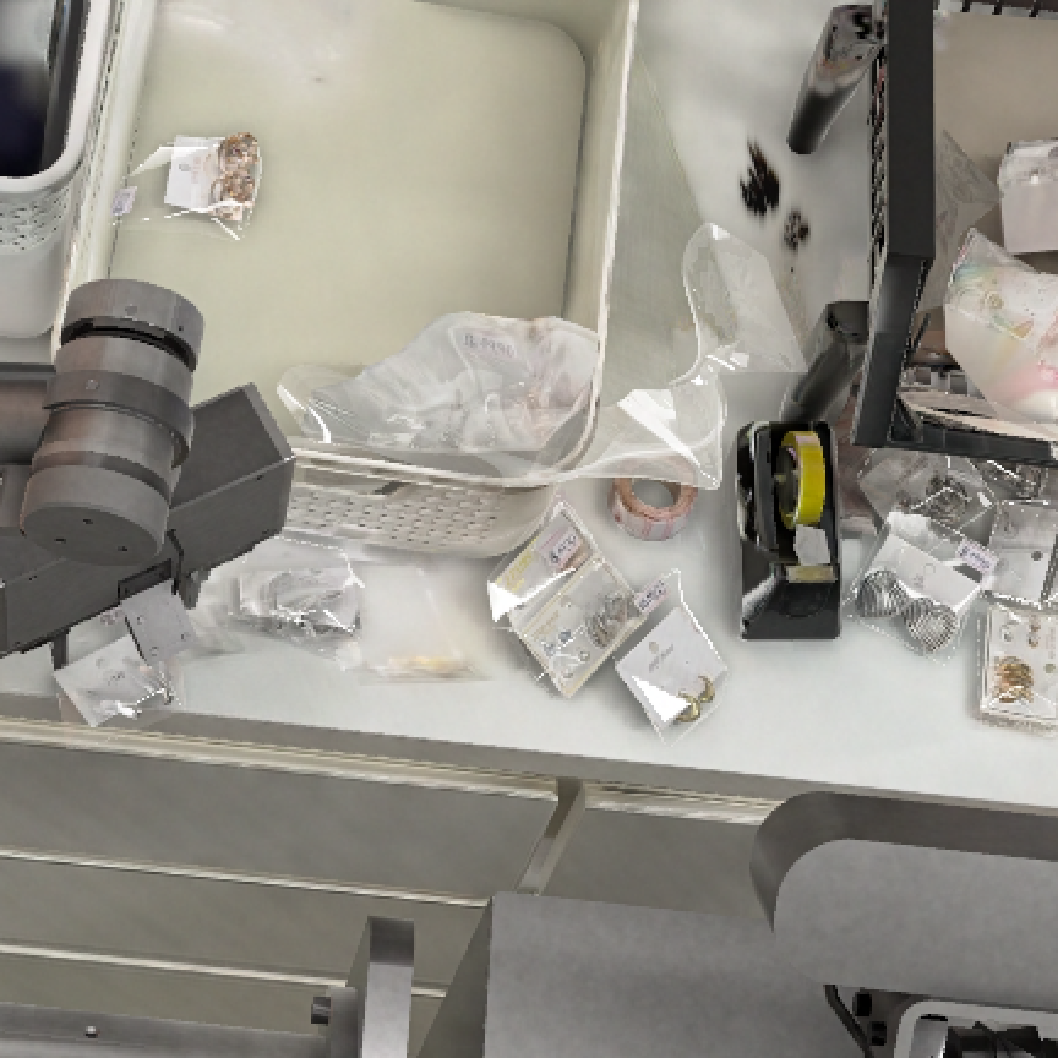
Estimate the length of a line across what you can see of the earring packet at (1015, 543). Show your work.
Physical size ≈ 3.8 cm
Edge pixels: (989, 536), (1057, 554)
Size in pixels = √((1057 − 989)² + (554 − 536)²) = 70 px
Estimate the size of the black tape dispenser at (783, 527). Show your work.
Physical size ≈ 11.8 cm
Edge pixels: (778, 421), (790, 641)
Size in pixels = √((790 − 778)² + (641 − 421)²) = 220 px
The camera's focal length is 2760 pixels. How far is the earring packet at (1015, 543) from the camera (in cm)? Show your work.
Depth = focal length × physical size / size in pixels = 2760 × 3.8 / 70 = 149.8 cm
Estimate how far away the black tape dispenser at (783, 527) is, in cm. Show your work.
Depth = focal length × physical size / size in pixels = 2760 × 11.8 / 220 = 148.0 cm
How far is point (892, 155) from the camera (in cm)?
129.2
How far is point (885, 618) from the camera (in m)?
1.464
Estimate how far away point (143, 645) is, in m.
1.290
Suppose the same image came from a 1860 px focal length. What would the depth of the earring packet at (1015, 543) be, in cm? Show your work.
Depth = focal length × physical size / size in pixels = 1860 × 3.8 / 70 = 101.0 cm
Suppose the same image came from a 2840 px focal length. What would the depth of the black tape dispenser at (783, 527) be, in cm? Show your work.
Depth = focal length × physical size / size in pixels = 2840 × 11.8 / 220 = 152.3 cm
